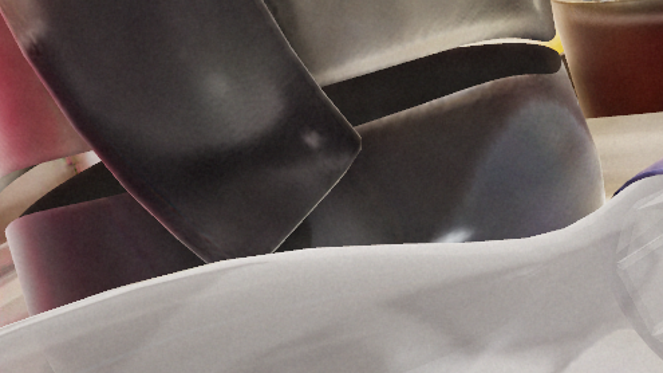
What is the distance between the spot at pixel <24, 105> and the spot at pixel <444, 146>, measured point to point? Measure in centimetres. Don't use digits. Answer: Eight centimetres.
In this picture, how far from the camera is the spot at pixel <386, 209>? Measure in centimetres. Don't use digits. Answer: Fifteen centimetres.
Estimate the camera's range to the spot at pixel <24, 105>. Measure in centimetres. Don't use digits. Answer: Fifteen centimetres.
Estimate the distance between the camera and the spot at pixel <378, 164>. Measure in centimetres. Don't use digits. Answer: Fifteen centimetres.
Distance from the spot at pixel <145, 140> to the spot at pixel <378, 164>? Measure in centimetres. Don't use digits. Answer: Five centimetres.
